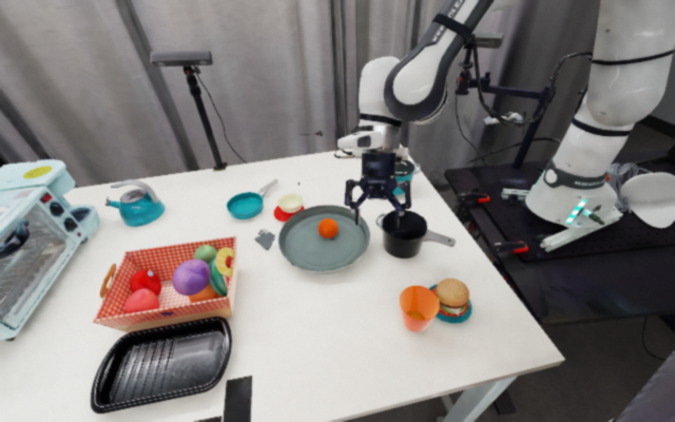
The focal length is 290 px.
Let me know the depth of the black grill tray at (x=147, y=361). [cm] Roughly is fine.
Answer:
About 60 centimetres from the camera.
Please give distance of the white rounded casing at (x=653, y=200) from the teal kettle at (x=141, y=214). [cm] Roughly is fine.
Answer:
Roughly 154 centimetres in a straight line.
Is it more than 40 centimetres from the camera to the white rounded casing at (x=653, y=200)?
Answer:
Yes.
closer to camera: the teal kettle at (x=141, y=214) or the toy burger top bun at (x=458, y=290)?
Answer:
Going with the toy burger top bun.
